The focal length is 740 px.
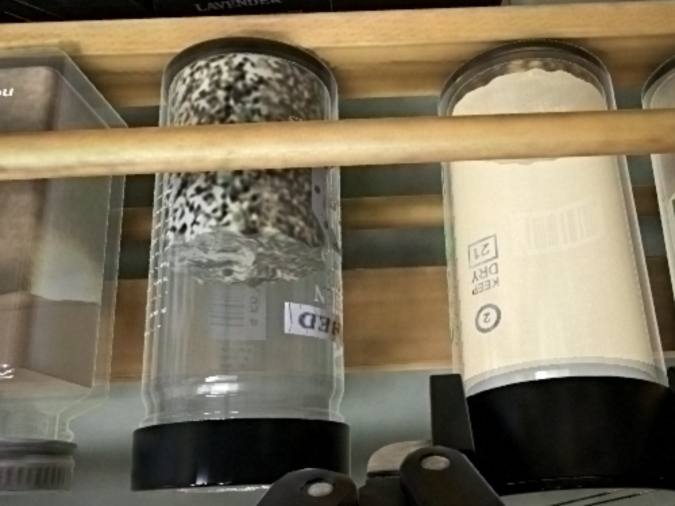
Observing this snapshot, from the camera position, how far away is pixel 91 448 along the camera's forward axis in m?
0.229

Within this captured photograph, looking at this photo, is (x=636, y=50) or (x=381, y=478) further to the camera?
(x=636, y=50)

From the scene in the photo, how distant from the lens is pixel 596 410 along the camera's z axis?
0.137 m

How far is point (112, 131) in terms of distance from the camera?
16.1 centimetres

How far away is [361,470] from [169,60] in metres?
0.128

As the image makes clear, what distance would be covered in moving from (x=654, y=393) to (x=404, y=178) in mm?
124

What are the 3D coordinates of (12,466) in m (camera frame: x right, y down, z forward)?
(-0.069, 0.046, 0.165)

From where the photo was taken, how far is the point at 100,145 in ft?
0.523

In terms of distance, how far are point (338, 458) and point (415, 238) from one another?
0.315 ft

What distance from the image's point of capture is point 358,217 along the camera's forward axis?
22.5 cm

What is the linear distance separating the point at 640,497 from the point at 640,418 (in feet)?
0.058

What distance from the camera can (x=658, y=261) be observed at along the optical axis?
0.220 metres

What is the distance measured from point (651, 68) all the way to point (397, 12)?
0.073 m

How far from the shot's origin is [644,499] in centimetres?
14.7

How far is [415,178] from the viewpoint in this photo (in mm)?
247

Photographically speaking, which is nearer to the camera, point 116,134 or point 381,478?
point 381,478

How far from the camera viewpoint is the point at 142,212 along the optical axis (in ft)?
0.754

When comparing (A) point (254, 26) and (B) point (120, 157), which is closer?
(B) point (120, 157)

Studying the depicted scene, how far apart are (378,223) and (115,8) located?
0.316ft

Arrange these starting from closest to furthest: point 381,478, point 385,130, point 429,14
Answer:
point 381,478, point 385,130, point 429,14

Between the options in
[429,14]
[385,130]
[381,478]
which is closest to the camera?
[381,478]

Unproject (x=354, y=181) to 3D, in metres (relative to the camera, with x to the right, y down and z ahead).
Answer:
(0.006, -0.024, 0.248)

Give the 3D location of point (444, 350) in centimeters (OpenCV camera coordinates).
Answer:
(3.2, 2.9, 21.6)
